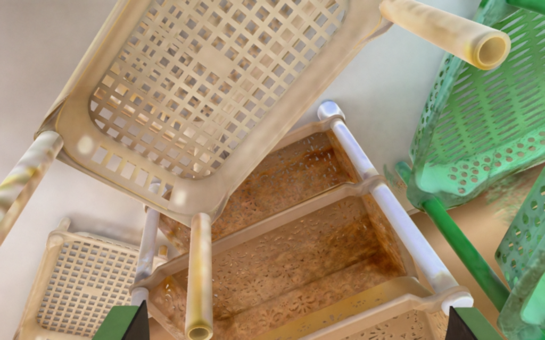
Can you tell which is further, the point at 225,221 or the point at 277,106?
the point at 225,221

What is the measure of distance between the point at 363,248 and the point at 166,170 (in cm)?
27.5

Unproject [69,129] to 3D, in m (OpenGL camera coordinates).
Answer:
(-0.174, 0.035, -0.341)

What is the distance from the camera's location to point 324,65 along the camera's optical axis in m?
0.357

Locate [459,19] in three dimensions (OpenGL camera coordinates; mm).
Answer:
(105, 85, -224)

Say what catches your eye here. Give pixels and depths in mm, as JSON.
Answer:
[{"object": "green corner rack", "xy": [529, 317], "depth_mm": 375}, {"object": "cream tray", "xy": [50, 256], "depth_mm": 601}, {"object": "cream leg", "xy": [485, 52], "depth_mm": 216}]

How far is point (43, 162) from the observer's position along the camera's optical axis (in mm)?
294

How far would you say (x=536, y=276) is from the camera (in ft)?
1.108

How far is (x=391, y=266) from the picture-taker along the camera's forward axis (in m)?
0.510

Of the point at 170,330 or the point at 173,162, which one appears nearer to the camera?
the point at 173,162

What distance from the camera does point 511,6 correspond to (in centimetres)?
42.6

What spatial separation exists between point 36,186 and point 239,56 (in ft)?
0.631

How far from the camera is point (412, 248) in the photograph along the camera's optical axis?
327mm

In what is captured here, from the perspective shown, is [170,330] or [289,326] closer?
[289,326]

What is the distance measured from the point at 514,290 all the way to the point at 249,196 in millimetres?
369

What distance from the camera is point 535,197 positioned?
36.0 cm

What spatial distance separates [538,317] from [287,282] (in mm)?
279

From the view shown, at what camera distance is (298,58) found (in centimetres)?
36.3
